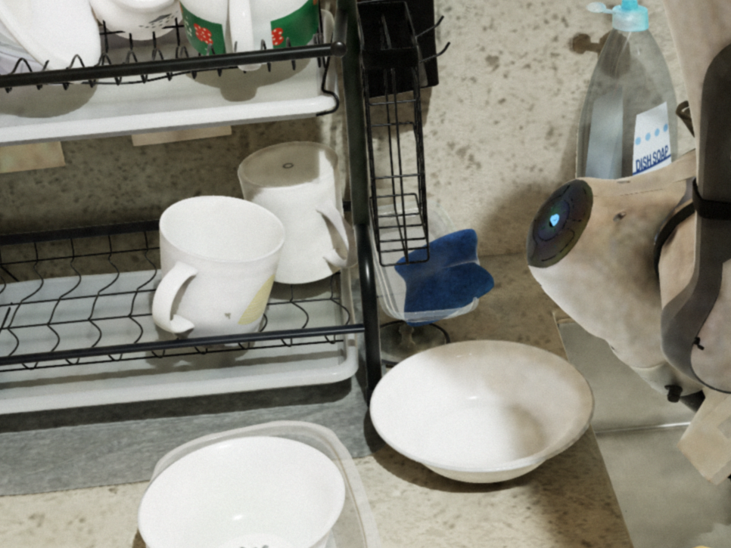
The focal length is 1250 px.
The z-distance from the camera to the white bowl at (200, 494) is 95 cm.
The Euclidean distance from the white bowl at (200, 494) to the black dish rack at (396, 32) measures 45 cm.
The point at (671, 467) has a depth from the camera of 123 cm.
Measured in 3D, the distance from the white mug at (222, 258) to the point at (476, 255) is 23 cm.
